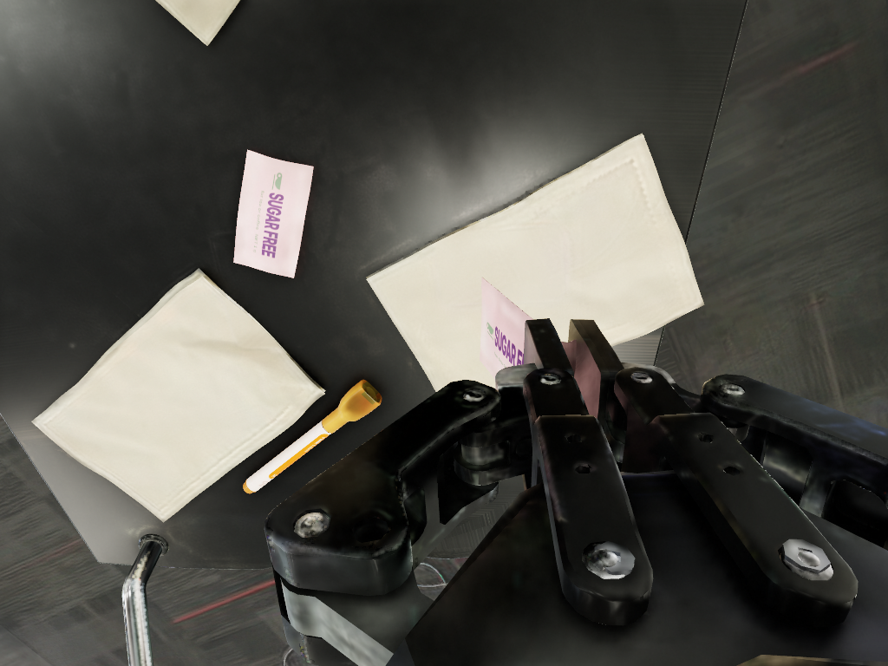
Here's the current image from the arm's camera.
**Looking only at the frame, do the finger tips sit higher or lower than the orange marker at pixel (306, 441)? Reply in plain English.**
In the frame, the finger tips appear higher than the orange marker at pixel (306, 441).

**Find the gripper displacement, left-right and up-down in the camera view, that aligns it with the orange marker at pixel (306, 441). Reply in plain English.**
You'd go 12.3 centimetres to the left and 12.9 centimetres down.

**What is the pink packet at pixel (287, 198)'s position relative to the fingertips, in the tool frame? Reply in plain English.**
It's 11.9 centimetres to the left, 2.2 centimetres up and 13.7 centimetres forward.

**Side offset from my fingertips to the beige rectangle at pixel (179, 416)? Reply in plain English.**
My estimate is 20.6 centimetres to the left.

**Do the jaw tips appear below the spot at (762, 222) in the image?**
Yes.

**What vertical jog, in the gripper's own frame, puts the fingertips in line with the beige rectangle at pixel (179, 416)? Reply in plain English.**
Should be 11.6 centimetres down.

